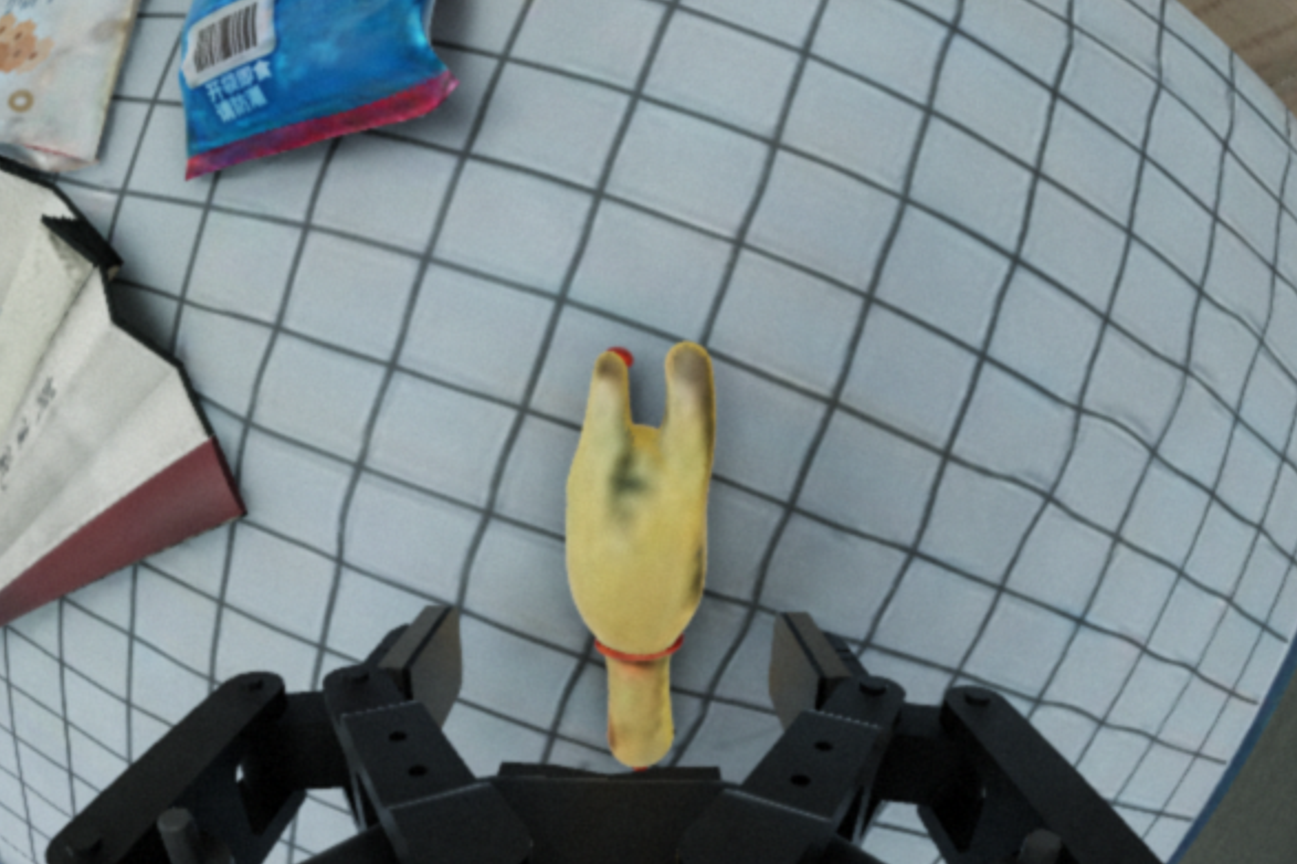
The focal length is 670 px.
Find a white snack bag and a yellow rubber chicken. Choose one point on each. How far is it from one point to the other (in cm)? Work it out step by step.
White snack bag: pixel (43, 116), depth ≈ 17.3 cm
Yellow rubber chicken: pixel (615, 593), depth ≈ 18.8 cm
Difference in the image plane ≈ 29.8 cm
Depth difference = 18.8 - 17.3 = 1.5 cm
Total distance = √(difference in the image plane² + depth difference²) = √(29.8² + 1.5²) = 29.8 cm
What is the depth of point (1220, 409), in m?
0.196
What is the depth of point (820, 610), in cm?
22.1
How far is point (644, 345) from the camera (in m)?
0.209
